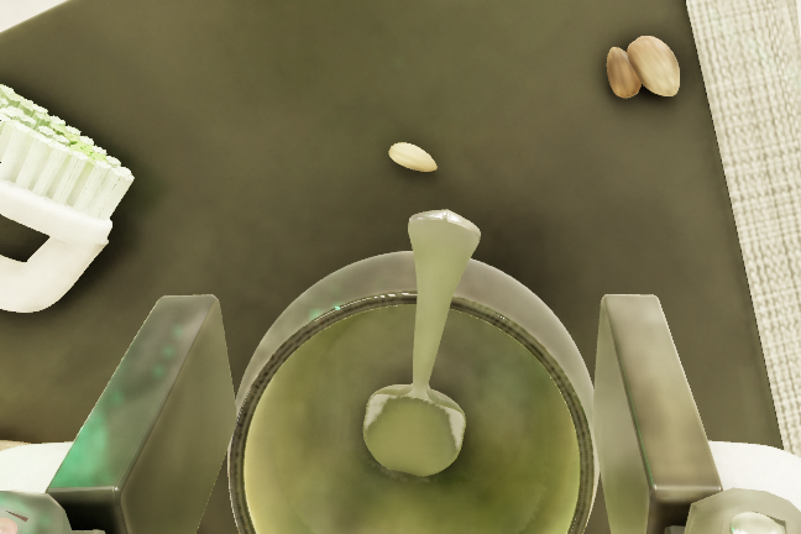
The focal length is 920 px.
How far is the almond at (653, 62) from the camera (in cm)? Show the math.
Physical size: about 2.4 cm
Edge pixels: (639, 37), (673, 96)
Apparent size = sqrt((673 - 639)^2 + (96 - 37)^2) = 68 px
Distance from the camera = focal length * physical size / apparent size = 920 * 2.4 / 68 = 32.5 cm
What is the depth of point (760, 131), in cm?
32.5
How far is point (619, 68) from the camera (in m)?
0.319
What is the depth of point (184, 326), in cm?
10.9
